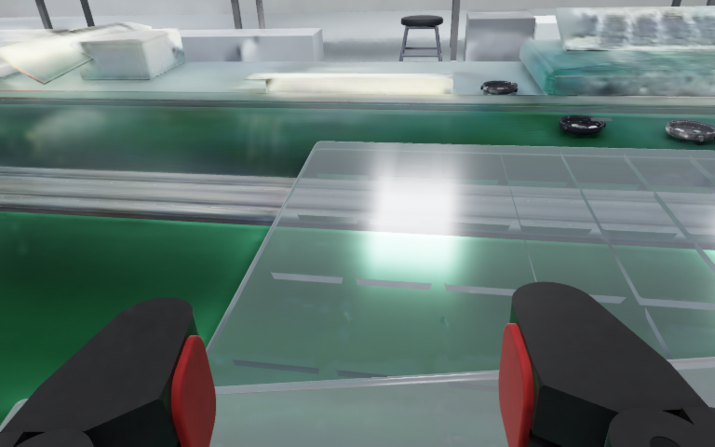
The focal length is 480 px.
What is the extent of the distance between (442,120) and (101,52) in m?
0.580

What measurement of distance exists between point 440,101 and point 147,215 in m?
0.385

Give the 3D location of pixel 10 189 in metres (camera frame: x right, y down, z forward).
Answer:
(-0.314, -0.031, 0.433)

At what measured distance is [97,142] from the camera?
0.546 metres

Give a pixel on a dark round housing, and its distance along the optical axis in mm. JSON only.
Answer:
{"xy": [566, 123], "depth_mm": 537}

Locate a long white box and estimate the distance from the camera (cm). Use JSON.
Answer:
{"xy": [426, 87], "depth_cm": 64.1}

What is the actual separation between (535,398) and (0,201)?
0.462 m

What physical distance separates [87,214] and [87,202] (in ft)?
0.054

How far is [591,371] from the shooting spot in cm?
11.9

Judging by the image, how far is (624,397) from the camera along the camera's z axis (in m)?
0.111

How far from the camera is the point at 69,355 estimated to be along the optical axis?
25.8 centimetres

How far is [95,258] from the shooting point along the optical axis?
339 mm

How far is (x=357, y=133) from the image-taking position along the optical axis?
0.544 m

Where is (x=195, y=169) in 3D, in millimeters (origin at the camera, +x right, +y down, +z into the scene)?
(-159, -53, 469)

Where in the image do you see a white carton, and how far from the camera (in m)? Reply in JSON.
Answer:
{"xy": [129, 47], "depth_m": 0.769}

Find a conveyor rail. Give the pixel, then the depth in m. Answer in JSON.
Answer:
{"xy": [77, 189], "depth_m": 0.428}

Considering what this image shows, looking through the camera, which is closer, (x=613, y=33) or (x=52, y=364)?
(x=52, y=364)

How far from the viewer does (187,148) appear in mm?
521

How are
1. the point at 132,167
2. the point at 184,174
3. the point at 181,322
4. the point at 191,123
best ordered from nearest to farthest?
the point at 181,322, the point at 184,174, the point at 132,167, the point at 191,123

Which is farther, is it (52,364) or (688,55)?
(688,55)

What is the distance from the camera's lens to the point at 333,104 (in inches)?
24.59
